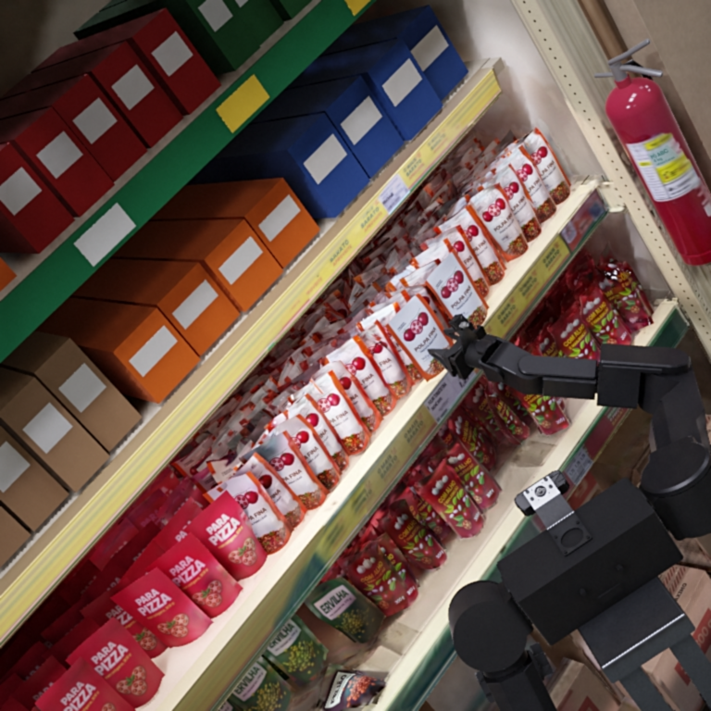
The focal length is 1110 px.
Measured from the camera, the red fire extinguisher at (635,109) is 233 centimeters away.
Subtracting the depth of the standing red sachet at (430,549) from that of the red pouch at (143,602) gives -38 centimeters.
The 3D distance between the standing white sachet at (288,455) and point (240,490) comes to 12 centimeters.
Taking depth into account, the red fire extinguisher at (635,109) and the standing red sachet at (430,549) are 105 centimeters apart.
